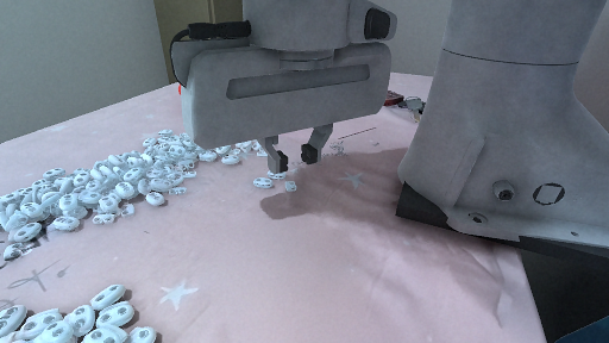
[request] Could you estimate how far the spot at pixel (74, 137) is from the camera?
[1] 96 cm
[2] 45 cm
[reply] 2
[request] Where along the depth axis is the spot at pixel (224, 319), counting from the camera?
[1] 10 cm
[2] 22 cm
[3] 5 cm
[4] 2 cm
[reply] 2
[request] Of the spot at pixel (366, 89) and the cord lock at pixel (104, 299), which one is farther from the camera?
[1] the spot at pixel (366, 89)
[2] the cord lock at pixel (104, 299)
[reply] 1
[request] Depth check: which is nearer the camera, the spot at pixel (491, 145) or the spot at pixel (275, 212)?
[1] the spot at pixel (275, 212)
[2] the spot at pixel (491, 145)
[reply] 2
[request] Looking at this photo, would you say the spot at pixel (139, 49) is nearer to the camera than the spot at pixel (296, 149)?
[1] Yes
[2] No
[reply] 2
